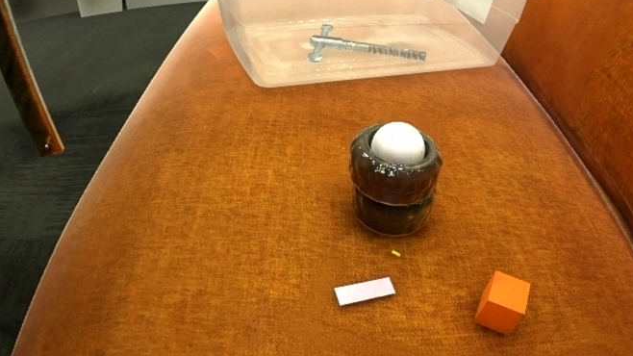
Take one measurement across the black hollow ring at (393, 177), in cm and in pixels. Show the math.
Physical size ≈ 5.9 cm
Edge pixels: (350, 156), (439, 174)
Size in pixels = √((439 - 350)² + (174 - 156)²) = 91 px
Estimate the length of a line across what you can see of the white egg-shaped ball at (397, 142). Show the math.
Physical size ≈ 3.4 cm
Edge pixels: (371, 142), (424, 142)
Size in pixels = 424 - 371 = 53 px
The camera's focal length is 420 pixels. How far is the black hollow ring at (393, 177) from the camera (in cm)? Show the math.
Distance = focal length × physical size / size in pixels = 420 × 5.9 / 91 = 27.2 cm
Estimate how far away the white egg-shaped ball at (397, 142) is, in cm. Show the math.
Distance = focal length × physical size / size in pixels = 420 × 3.4 / 53 = 26.9 cm
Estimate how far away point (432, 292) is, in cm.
26.4
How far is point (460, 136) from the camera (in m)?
0.398
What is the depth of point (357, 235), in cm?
30.0
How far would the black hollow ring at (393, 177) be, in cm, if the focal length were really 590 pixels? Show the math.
Distance = focal length × physical size / size in pixels = 590 × 5.9 / 91 = 38.3 cm
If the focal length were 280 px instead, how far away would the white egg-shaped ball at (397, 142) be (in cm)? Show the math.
Distance = focal length × physical size / size in pixels = 280 × 3.4 / 53 = 18.0 cm
